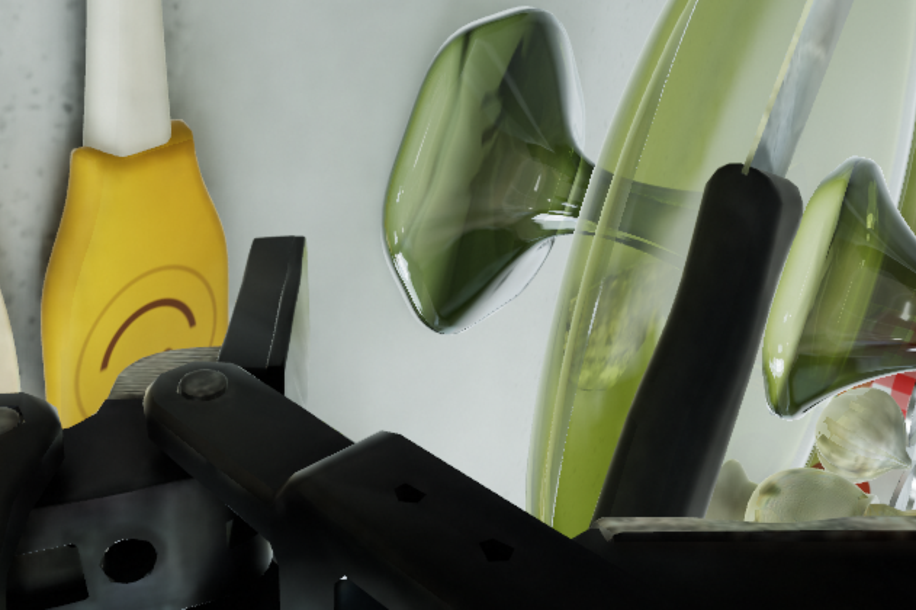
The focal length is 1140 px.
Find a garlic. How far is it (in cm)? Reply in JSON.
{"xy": [860, 420], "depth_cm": 40.8}
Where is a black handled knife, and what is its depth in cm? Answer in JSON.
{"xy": [703, 372], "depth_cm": 25.0}
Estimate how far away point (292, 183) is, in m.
0.33
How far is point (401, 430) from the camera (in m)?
0.41
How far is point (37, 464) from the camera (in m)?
0.10
